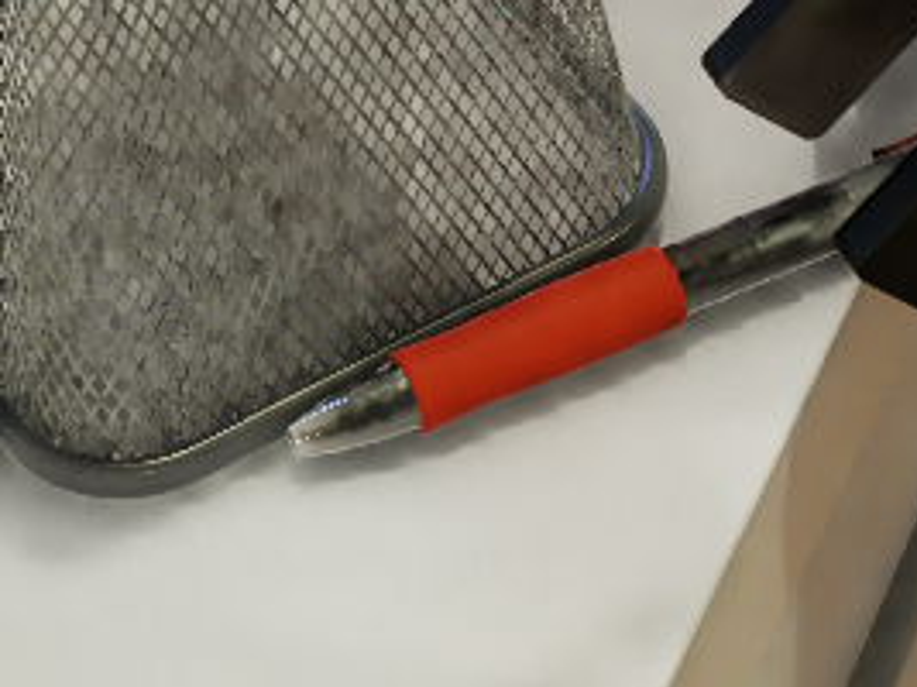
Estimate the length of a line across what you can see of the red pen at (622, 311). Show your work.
Real size: about 1.2 cm
Edges: (601, 261), (637, 346)
Size in the image = sqrt((637 - 601)^2 + (346 - 261)^2) = 92 px
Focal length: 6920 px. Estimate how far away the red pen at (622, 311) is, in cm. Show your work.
Depth = focal length * real size / size in the image = 6920 * 1.2 / 92 = 90.3 cm
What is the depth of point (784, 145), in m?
0.923
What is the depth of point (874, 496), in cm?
104.2
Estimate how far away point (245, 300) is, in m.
0.876
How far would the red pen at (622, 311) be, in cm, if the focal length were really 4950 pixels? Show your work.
Depth = focal length * real size / size in the image = 4950 * 1.2 / 92 = 64.6 cm
